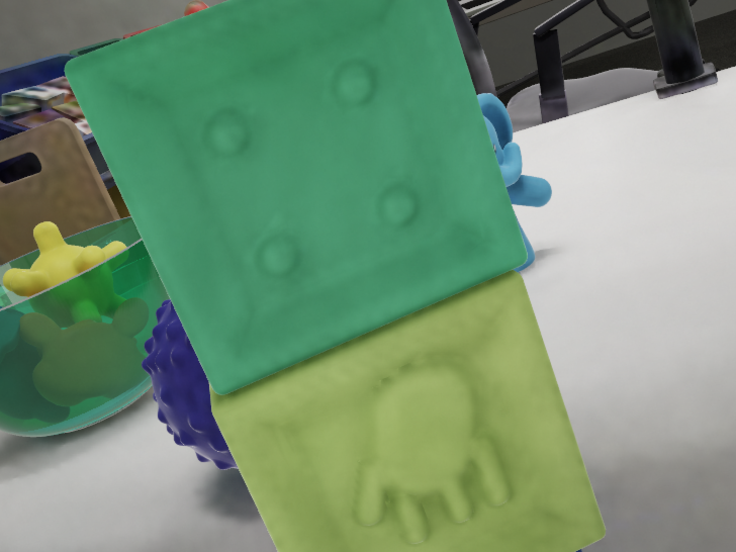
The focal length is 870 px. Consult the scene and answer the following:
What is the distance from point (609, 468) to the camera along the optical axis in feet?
0.866

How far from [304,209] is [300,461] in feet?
0.135

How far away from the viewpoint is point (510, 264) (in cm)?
13.9

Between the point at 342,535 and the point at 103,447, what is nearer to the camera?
the point at 342,535

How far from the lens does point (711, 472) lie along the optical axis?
24.4 centimetres

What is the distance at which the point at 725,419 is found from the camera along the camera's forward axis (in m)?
0.265

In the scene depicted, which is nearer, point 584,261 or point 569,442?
point 569,442

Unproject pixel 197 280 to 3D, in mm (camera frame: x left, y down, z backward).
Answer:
(25, 1, -129)

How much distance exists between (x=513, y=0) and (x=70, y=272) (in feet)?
5.723

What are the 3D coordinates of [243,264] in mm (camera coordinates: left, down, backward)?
(19, -2, -132)

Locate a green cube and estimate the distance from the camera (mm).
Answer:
[365,109], 131 mm

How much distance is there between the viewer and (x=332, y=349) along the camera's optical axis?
0.137 metres

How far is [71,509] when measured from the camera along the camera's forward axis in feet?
1.244

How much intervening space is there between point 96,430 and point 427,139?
37.2cm

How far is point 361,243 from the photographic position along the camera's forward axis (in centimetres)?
13.6

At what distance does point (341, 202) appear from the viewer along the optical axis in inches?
5.25

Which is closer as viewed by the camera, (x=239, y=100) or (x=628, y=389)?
(x=239, y=100)
